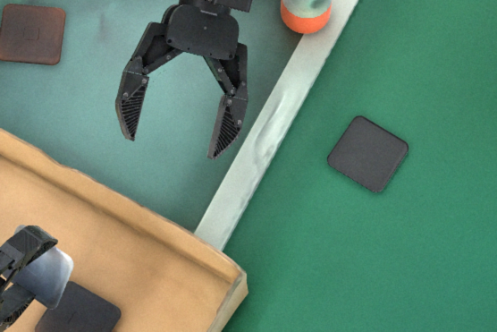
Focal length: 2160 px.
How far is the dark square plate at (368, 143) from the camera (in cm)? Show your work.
Real span ≈ 7.4 cm
Edge pixels: (341, 136), (394, 171)
Apparent span = √((394 - 341)² + (171 - 136)²) = 64 px
Depth = focal length · real span / apparent span = 2160 · 7.4 / 64 = 249.8 cm
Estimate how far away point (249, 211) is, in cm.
246.8
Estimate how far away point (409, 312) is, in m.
2.431
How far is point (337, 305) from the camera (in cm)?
242.9
